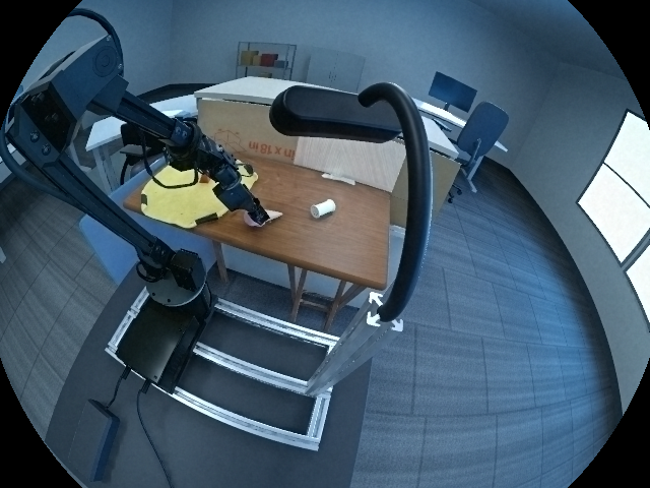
[request] Point 425,340 is how far from the camera, in millimetres?
[reply] 1117 mm
[request] I want to know how far point 67,188 is from the camera. Give it in millimetres.
[reply] 91 mm
[request] How far into the scene is point 208,275, counting from the camera, in millimetres?
[reply] 1142 mm
[request] How far is point 459,411 from me, looking through this camera, in millimetres?
[reply] 845 mm
[request] Measured from the camera, is point 167,445 farther than point 464,447?
[reply] no
